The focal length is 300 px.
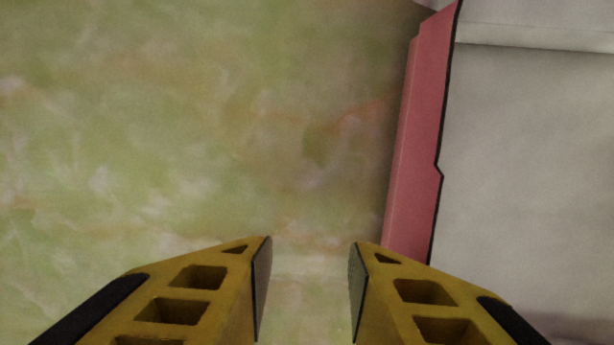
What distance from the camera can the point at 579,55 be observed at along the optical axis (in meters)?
0.120

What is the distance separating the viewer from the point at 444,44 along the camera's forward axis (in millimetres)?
82

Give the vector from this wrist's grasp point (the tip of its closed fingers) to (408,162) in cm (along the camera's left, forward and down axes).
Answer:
(-3.2, 0.5, -2.6)

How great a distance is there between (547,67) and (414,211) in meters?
0.087

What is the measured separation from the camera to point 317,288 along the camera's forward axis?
0.153 metres

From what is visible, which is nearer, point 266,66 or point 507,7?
point 507,7

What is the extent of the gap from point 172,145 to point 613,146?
0.191 m

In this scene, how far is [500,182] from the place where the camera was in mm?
132

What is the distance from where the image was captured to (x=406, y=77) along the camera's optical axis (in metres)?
0.127

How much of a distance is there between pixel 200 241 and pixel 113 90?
8.3cm

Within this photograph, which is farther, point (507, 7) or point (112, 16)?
point (112, 16)

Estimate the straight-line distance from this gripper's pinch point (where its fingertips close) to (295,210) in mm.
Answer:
50

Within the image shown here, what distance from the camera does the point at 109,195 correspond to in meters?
0.153

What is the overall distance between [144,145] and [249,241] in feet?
0.306

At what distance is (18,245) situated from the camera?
164 mm

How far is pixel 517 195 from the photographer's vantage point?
13.3 cm

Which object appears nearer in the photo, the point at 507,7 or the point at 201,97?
the point at 507,7

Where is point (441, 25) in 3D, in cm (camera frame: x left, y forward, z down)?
(-3.7, 8.4, -4.1)

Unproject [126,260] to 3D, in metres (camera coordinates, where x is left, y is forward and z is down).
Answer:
(0.095, 0.160, 0.046)

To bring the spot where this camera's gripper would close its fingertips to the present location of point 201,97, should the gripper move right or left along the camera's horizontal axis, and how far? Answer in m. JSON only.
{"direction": "left", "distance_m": 0.050}

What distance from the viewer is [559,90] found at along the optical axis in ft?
0.403

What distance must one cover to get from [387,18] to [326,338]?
155 mm

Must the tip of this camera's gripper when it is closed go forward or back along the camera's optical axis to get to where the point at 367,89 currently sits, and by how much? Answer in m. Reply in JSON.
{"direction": "forward", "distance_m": 0.036}

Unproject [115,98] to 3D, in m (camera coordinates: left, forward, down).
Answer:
(0.089, 0.142, -0.035)

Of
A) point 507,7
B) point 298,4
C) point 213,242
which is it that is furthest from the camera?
point 213,242

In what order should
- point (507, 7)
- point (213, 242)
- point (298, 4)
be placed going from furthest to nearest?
1. point (213, 242)
2. point (298, 4)
3. point (507, 7)
